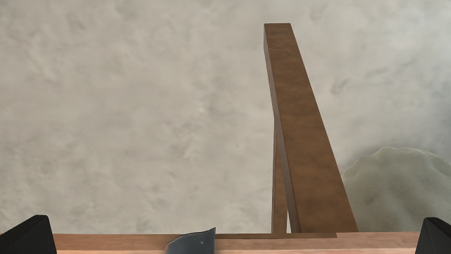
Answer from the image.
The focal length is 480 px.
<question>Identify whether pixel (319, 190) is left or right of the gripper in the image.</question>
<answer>right</answer>
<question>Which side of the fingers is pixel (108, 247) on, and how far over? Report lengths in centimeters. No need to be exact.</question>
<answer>left by 10 cm</answer>
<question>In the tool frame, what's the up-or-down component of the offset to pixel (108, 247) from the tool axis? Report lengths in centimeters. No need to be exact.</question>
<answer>down by 18 cm</answer>
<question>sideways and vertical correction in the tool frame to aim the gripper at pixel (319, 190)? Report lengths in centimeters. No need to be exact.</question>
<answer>right by 9 cm, down by 23 cm</answer>
